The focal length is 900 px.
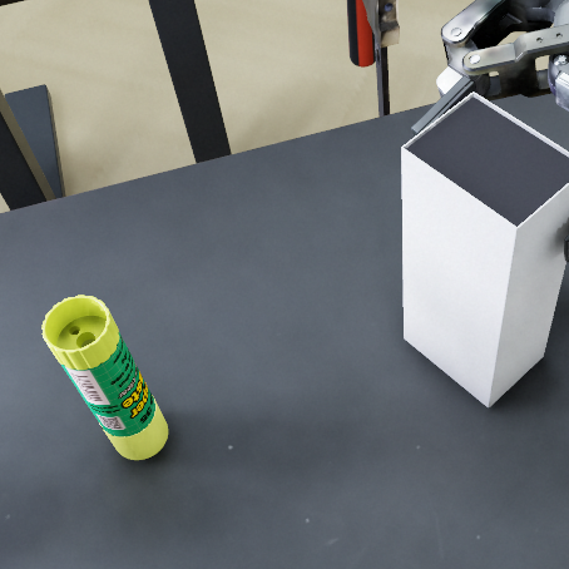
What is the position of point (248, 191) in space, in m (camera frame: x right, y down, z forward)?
(-0.022, -0.059, 0.585)

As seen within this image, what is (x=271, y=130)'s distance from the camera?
64.94 inches

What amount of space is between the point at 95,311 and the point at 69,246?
0.17 meters

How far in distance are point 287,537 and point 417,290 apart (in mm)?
141

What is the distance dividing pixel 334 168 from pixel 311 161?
17mm

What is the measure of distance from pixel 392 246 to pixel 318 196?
0.06 metres

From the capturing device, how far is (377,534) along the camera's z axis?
44.2cm

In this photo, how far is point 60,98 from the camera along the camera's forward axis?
1.76 m

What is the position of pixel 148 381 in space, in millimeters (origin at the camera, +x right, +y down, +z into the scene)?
(-76, 56, 511)

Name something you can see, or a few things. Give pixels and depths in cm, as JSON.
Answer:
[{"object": "green glue stick", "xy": [102, 357], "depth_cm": 40.0}]

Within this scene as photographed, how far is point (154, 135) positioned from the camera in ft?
5.50

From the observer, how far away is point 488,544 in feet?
1.42

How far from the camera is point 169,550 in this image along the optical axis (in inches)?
17.76

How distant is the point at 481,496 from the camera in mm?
447

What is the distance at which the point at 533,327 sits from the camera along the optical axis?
1.454ft
